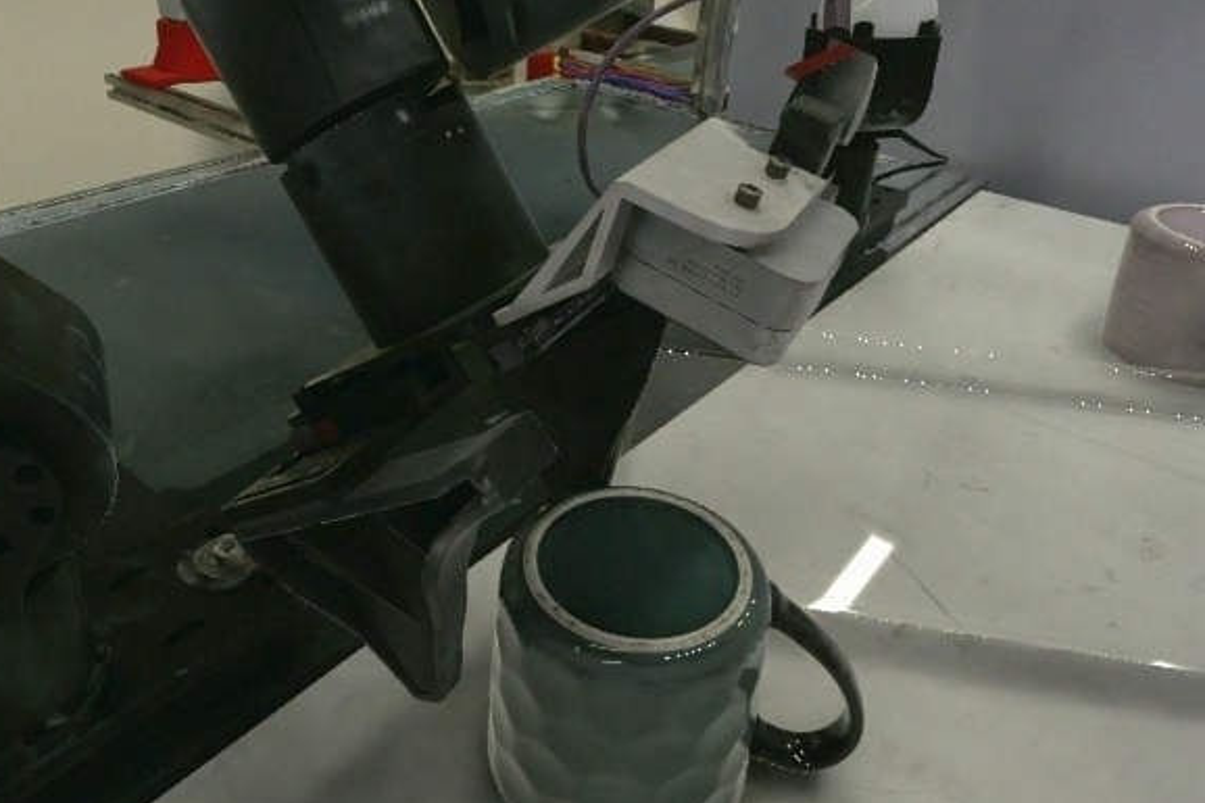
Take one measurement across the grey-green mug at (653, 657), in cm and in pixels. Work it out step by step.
Real span ≈ 11.2 cm
Endpoints: (489, 758), (775, 583)
Apparent span = √((775 − 489)² + (758 − 583)²) = 335 px
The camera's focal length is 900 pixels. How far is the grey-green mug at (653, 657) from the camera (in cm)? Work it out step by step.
Depth = focal length × real span / apparent span = 900 × 11.2 / 335 = 30.1 cm
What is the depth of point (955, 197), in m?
0.844
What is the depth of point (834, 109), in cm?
20.8
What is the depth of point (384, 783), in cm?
30.9
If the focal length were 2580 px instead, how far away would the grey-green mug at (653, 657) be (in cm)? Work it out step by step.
Depth = focal length × real span / apparent span = 2580 × 11.2 / 335 = 86.3 cm
